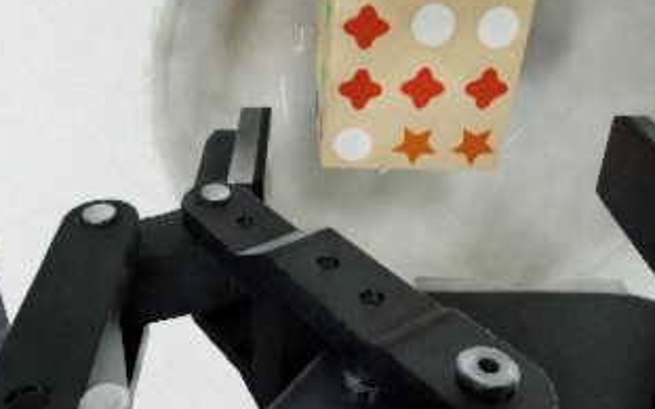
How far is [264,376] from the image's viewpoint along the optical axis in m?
0.104

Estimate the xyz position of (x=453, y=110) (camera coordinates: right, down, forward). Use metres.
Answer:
(0.036, -0.027, 0.192)

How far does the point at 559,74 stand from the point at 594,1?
0.028 m

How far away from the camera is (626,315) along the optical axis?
0.094 m

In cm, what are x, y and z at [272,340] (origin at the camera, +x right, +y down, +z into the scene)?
(-0.8, 1.9, 9.8)

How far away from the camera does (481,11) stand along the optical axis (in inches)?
6.97

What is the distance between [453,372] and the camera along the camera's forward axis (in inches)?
2.90

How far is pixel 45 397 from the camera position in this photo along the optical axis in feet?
0.256

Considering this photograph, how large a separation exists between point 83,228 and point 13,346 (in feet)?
0.082

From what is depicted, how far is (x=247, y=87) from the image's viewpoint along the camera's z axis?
22.8 cm

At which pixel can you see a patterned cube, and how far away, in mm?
[432, 62], 184 mm

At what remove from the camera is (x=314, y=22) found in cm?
23.3

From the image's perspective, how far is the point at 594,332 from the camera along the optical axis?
0.298ft
